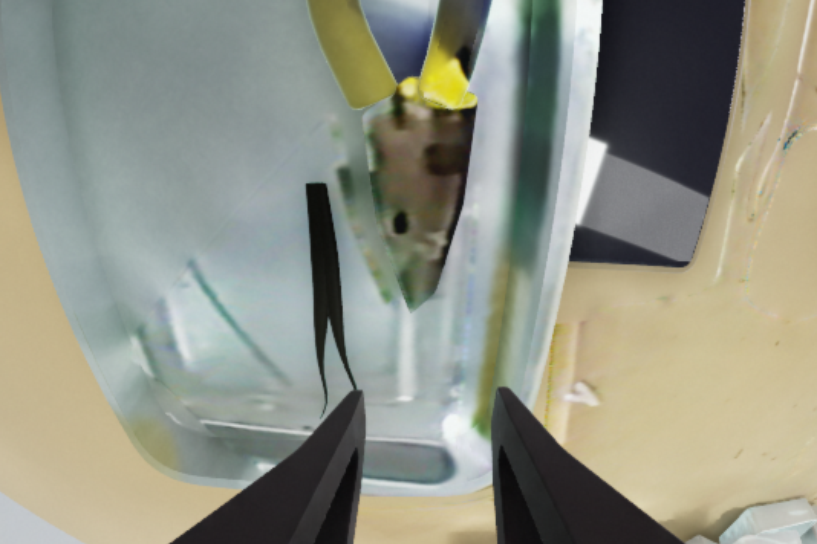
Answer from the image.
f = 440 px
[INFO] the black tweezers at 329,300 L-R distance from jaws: 1.6 inches left
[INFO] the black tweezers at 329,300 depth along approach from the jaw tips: 2.5 inches
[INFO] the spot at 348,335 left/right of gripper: left
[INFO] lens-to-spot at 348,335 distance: 7.4 inches
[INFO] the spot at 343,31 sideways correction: 1.0 inches left
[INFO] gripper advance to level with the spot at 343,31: 2.0 inches
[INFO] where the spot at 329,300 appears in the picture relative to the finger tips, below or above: above
